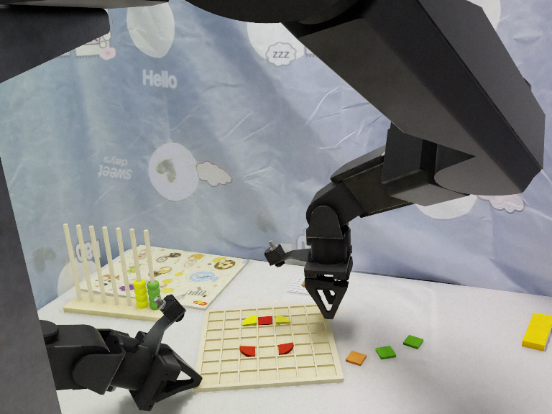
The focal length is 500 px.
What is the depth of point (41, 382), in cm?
31.4
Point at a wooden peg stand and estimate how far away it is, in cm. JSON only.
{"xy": [112, 306], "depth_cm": 94.9}
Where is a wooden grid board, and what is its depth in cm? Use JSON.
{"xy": [227, 357], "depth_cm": 79.4}
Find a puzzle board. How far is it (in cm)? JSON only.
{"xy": [213, 286], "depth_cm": 101.4}
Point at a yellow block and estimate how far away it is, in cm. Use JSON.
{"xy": [543, 324], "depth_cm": 82.2}
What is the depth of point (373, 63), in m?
0.337
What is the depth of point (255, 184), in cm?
105.3
